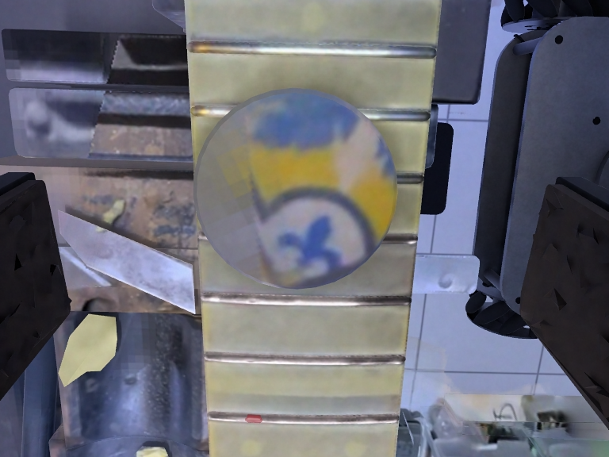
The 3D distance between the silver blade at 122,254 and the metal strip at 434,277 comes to twelve centimetres.
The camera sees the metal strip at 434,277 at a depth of eighteen centimetres.
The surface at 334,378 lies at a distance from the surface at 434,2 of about nine centimetres.
